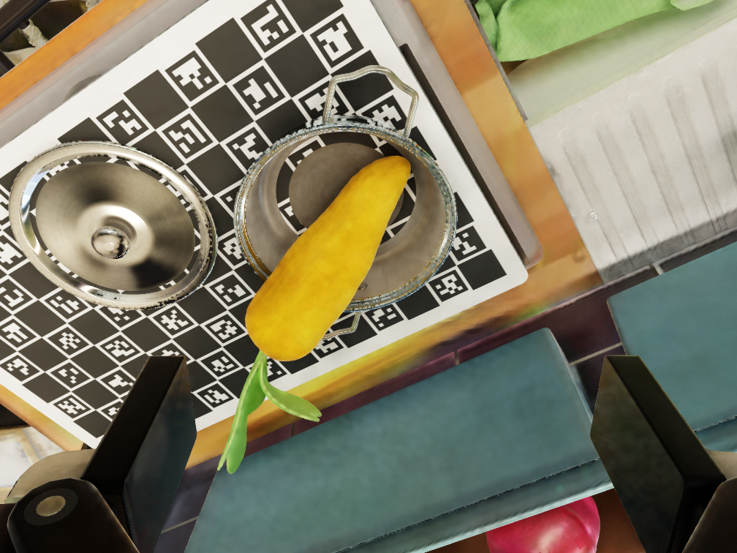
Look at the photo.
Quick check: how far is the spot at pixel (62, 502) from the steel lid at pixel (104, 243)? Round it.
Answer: 24 cm
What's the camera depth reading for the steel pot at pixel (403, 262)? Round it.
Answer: 32 cm
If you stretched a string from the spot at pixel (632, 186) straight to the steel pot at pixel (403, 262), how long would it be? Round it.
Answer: 14 cm
